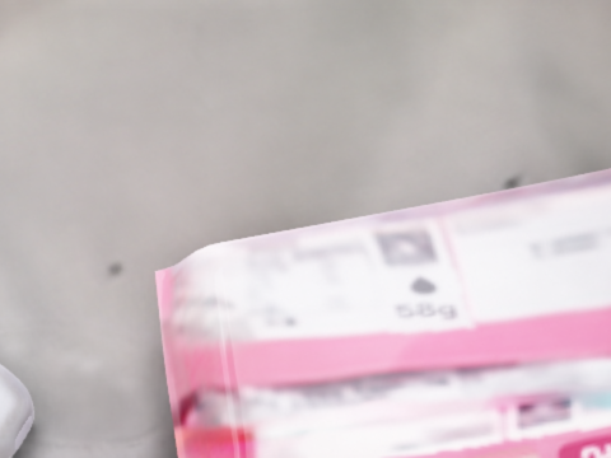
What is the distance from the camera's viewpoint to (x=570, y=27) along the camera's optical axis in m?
0.615

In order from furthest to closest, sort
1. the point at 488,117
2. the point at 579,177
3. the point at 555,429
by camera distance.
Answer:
the point at 488,117 → the point at 579,177 → the point at 555,429

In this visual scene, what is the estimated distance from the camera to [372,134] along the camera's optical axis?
598 mm

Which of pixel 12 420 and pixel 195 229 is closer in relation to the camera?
pixel 12 420

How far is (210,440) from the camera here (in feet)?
1.721

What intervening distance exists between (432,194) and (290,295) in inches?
2.48

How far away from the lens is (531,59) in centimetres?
61.0

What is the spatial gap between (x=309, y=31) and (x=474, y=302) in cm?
10.1

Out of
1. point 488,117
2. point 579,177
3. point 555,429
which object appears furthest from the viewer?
point 488,117

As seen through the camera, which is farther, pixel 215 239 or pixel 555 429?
pixel 215 239

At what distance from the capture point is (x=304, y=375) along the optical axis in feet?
1.729

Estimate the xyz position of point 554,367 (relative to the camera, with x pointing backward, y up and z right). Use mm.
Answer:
(-525, -25, 45)

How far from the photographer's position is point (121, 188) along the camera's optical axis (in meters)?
0.592

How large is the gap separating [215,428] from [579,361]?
0.221 feet

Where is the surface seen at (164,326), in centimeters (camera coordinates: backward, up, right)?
(-54.3, -1.8, -2.6)

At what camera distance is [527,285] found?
1.765 feet

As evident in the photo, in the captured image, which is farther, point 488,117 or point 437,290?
point 488,117

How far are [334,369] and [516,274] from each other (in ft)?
0.132

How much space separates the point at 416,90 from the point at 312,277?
79 millimetres

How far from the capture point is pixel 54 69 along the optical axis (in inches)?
24.01

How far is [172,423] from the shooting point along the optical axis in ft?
1.833

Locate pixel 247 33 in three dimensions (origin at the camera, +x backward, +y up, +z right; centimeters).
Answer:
(-61.4, 4.2, -1.2)

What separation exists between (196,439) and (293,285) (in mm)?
35
